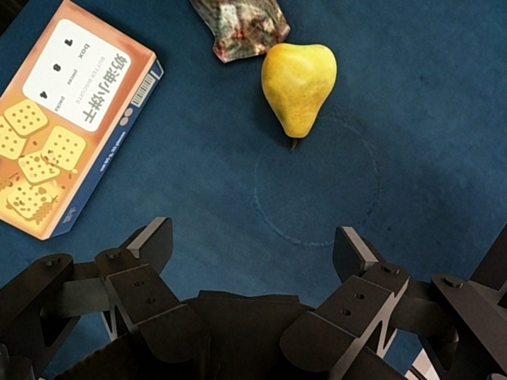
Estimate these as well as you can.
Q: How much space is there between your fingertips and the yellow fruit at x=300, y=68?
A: 17.2 cm.
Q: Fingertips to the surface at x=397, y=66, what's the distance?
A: 31.3 cm.
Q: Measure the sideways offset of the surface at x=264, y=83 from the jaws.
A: 0.7 cm right.
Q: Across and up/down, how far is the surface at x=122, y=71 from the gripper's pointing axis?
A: 12.6 cm left, 10.0 cm up.
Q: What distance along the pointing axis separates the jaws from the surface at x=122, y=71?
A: 13.6 cm.
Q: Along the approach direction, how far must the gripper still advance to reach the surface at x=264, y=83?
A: 15.3 cm.
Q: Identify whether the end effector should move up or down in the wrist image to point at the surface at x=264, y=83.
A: Up.
